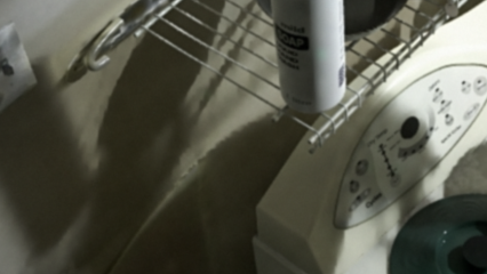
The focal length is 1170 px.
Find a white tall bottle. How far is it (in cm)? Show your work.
Pixel: (302, 35)
Opposite edges: (272, 11), (342, 9)
Size in the image = √((342 - 272)² + (11 - 9)²) = 70 px
True size ≈ 7.7 cm
Depth = focal length × true size / size in the image = 1170 × 7.7 / 70 = 128.7 cm
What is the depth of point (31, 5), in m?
1.366
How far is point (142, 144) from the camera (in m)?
1.688
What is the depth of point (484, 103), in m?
1.738
